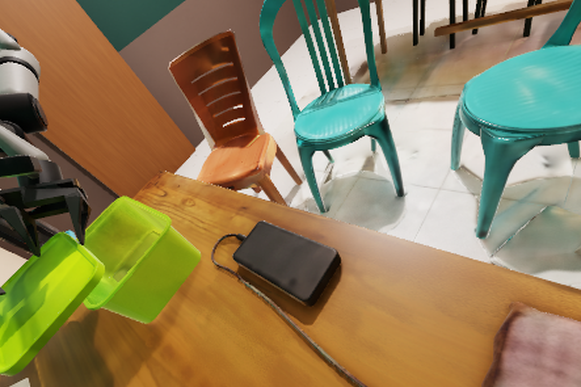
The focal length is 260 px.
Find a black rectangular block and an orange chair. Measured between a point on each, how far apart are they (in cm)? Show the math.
Black rectangular block: at (285, 255), depth ≈ 35.8 cm
Orange chair: at (235, 163), depth ≈ 127.0 cm
Difference across the image ≈ 40.2 cm
Depth difference = 127.0 - 35.8 = 91.2 cm
Straight-line distance = sqrt(difference across the image^2 + depth difference^2) = sqrt(40.2^2 + 91.2^2) = 99.7 cm
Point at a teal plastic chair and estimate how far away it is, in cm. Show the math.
Position in the image: (349, 116)
Opposite edges: (286, 94), (377, 76)
Size in the image = sqrt((377 - 286)^2 + (94 - 76)^2) = 93 px
Real size ≈ 39.8 cm
Depth = focal length * real size / size in the image = 260 * 39.8 / 93 = 111.3 cm
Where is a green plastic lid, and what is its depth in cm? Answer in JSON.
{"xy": [16, 315], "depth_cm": 37.7}
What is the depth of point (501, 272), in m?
0.258
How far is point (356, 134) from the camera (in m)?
1.030
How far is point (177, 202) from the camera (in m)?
0.617
